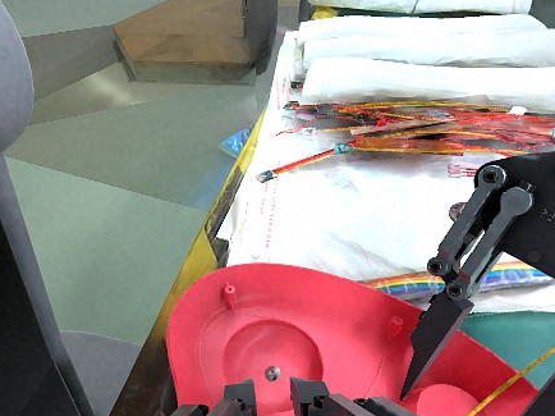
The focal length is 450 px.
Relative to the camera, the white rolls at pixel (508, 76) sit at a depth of 15.8 inches.
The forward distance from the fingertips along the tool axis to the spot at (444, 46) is 9.1 inches.
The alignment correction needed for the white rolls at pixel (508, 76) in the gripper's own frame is 8.8 inches right and 8.8 inches up.
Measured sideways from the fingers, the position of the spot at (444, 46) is 7.6 inches right.
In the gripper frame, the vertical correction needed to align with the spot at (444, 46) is 10.8 inches up.
